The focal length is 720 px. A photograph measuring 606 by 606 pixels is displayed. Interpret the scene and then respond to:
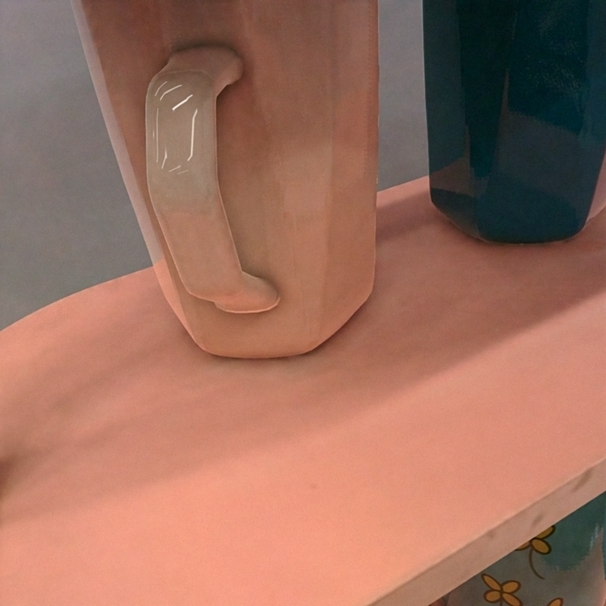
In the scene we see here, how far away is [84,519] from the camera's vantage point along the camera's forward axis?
180 millimetres

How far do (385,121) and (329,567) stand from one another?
34.9 cm

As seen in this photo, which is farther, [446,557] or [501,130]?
[501,130]

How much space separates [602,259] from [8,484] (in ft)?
0.709

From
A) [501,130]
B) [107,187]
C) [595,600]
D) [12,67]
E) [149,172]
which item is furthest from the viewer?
[107,187]

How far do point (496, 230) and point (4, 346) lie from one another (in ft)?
0.611

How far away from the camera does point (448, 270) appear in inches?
10.79

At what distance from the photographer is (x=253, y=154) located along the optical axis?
0.602 feet

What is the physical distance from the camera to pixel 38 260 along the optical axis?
38.1 centimetres

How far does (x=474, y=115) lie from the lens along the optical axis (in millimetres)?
257

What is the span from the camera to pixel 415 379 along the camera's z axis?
0.217 m

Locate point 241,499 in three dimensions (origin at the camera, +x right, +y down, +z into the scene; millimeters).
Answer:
(-15, 49, 181)

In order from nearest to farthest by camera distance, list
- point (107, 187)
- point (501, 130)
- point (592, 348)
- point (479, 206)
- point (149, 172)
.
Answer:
1. point (149, 172)
2. point (592, 348)
3. point (501, 130)
4. point (479, 206)
5. point (107, 187)

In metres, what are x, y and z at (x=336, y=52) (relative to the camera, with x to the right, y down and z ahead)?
(0.008, -0.062, 0.179)

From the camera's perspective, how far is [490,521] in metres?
0.168

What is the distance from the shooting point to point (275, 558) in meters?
0.164

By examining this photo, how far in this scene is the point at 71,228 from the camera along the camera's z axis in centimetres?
38.3

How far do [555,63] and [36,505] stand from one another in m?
0.207

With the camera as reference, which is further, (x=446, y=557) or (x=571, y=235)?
(x=571, y=235)

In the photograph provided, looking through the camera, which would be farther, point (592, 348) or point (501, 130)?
point (501, 130)

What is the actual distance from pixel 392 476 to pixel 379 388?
0.037 m

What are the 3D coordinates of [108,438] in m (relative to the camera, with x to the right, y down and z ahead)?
(-0.055, 0.039, 0.206)

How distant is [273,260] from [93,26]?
0.075m
